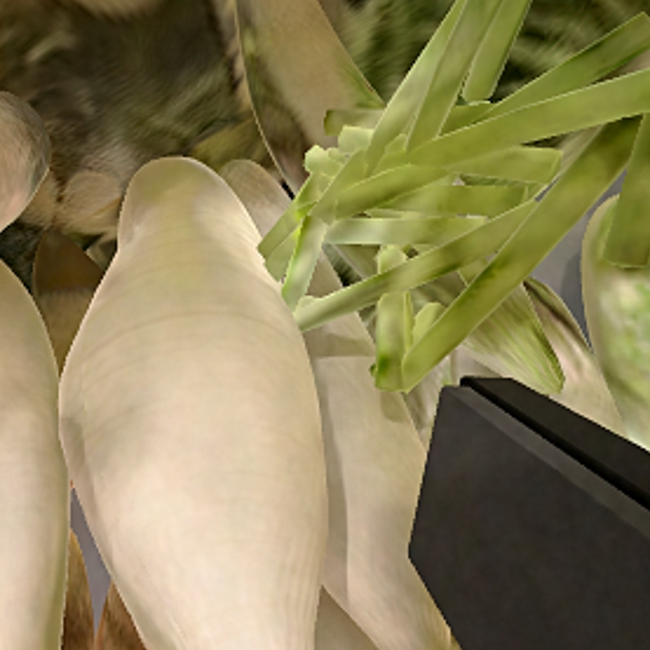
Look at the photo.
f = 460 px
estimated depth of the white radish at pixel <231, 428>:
69 millimeters.
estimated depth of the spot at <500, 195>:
101 millimeters.
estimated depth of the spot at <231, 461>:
66 millimeters.
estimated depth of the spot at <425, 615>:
99 millimeters.
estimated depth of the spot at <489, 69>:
100 millimeters.
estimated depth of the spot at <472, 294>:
92 millimeters.
